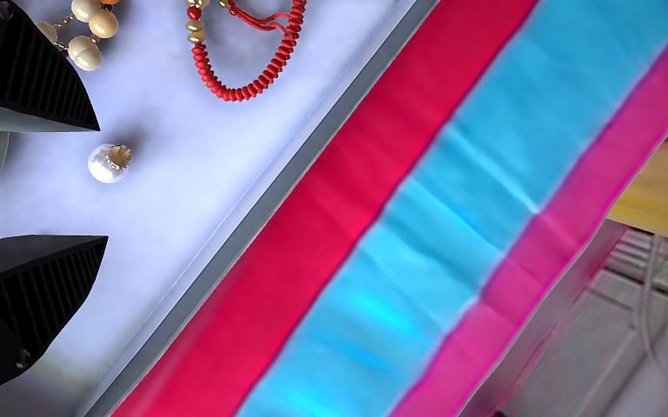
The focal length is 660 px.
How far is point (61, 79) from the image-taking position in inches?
6.22

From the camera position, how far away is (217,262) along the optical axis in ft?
0.801

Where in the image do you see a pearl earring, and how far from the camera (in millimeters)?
(107, 171), 231 millimeters

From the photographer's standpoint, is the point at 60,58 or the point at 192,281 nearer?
the point at 60,58

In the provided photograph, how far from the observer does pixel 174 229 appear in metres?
0.258

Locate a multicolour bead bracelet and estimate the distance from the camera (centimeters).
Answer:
(83,58), 22.4 centimeters

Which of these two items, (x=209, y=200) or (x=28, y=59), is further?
(x=209, y=200)

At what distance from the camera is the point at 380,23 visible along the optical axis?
268mm

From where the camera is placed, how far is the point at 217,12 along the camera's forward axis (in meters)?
0.246

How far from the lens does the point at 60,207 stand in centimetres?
24.2

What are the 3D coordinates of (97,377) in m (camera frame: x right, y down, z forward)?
(-0.094, 0.067, 0.260)

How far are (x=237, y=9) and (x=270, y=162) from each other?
0.198 ft

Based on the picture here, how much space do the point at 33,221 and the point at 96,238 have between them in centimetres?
8.2

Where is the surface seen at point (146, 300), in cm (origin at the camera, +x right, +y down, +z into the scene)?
(-7.4, 3.6, 26.0)

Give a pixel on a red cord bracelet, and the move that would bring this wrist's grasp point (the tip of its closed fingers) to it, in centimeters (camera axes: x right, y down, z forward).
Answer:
(293, 28), offset (6.2, -5.7, 5.0)

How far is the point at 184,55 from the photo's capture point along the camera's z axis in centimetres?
24.5

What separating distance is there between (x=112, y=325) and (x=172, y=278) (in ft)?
0.096

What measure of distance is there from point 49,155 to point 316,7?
0.378ft

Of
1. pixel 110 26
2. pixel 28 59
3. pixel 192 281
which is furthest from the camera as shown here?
pixel 192 281

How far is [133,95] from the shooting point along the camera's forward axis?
24.2cm
